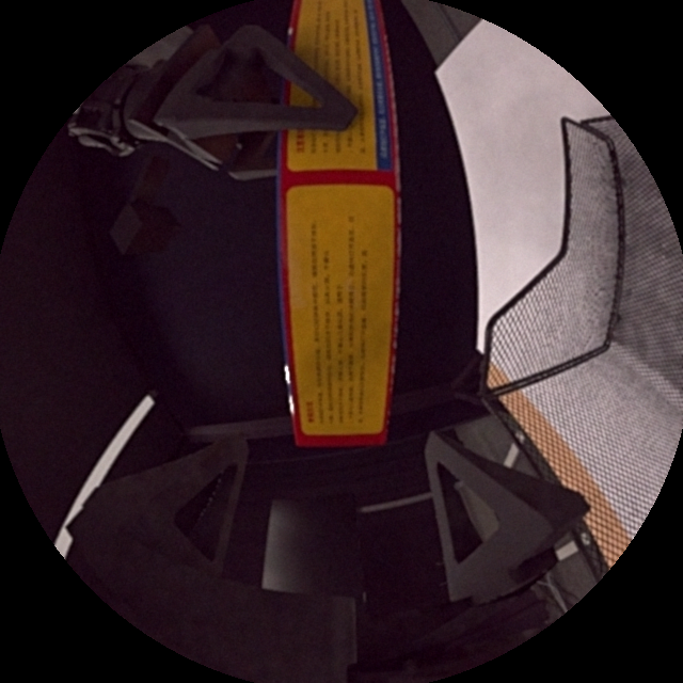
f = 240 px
Measured point to point, the black wire mesh basket near 561,254 and the surface at 330,391 are 0.152 m apart.
The depth of the black wire mesh basket near 561,254 is 0.090 m.
The straight-line distance between the surface at 403,400 and the surface at 383,140 is 1.289 m.
When the surface at 403,400 and the surface at 541,377 are compared by camera distance, the farther is the surface at 403,400.
In this image, the depth of the surface at 383,140 is roughly 0.080 m.
The surface at 359,408 sits 0.125 m from the camera.
The depth of the surface at 335,553 is 0.981 m.
